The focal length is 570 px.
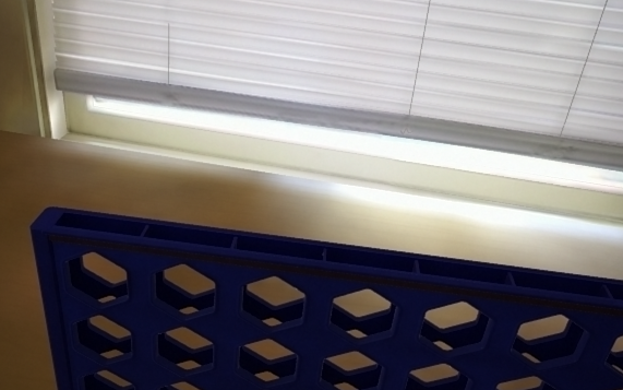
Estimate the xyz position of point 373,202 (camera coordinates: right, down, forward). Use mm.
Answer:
(79, 10, 733)

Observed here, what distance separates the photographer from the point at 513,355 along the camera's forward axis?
223mm

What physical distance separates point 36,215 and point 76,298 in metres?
0.457

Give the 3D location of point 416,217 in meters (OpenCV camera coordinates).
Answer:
(0.128, 0.028, 0.712)

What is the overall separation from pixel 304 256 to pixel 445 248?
46.8 cm

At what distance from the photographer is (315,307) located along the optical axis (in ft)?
0.716

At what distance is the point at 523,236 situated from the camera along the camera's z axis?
0.703 m

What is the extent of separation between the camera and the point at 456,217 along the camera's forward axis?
28.46 inches

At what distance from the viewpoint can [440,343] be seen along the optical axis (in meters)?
0.530

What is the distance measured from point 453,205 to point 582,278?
535 mm

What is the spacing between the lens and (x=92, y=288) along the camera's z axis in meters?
0.238

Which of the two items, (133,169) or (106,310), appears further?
(133,169)

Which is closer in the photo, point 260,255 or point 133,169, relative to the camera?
point 260,255

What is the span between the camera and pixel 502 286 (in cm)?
20.9

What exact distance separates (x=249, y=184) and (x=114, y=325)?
0.287 metres

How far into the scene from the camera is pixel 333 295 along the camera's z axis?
215 mm

